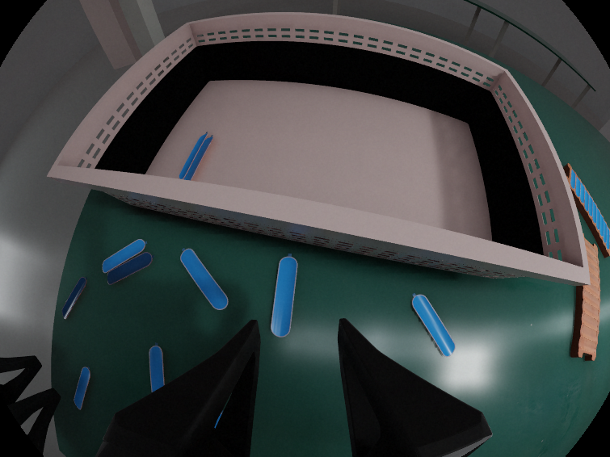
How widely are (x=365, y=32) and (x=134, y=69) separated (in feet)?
0.818

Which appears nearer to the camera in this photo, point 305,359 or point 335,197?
point 305,359

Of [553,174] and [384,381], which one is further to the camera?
[553,174]

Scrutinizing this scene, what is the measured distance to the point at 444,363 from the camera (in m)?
0.147

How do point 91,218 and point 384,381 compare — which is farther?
point 91,218

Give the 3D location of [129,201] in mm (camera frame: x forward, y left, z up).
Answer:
(185, 168, 26)

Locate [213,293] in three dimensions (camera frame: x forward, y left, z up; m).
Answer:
(0.171, 0.071, -0.051)

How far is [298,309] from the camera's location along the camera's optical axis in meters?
0.168

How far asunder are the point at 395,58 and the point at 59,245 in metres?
1.845

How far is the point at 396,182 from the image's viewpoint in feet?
0.678

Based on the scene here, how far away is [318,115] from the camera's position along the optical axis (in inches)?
9.52

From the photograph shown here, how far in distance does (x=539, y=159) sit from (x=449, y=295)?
0.151 m

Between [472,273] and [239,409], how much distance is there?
0.195m

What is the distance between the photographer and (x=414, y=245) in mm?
87

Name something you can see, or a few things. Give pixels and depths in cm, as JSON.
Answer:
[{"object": "blue rounded strip", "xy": [280, 323], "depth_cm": 16.3}, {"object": "perforated basket", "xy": [350, 161], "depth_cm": 21.6}]

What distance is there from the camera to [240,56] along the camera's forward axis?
245 mm

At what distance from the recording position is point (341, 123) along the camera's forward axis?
0.775 ft

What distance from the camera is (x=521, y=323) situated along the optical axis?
0.152 m
